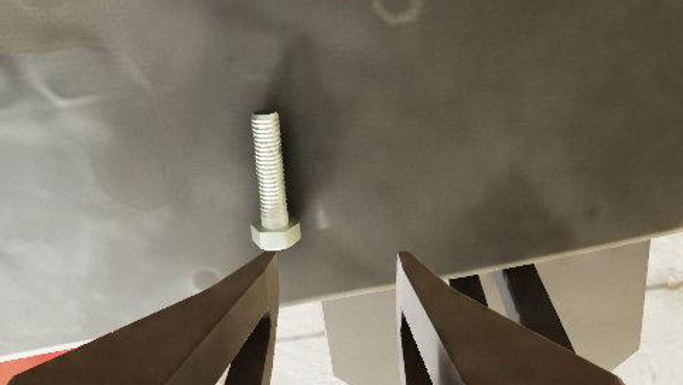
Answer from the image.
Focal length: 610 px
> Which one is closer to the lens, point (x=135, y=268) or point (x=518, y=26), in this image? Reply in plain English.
It looks like point (x=518, y=26) is nearer.
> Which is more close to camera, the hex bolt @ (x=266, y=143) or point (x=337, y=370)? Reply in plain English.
It's the hex bolt @ (x=266, y=143).
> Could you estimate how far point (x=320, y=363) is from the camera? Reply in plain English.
Estimated at 1546 mm.
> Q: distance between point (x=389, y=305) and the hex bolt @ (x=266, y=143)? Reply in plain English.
1004 mm or so.
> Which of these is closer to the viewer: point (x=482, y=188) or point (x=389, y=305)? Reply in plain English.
The nearer one is point (x=482, y=188).
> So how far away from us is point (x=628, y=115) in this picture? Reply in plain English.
It's 186 mm away.
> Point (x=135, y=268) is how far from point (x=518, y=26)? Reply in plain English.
~150 mm
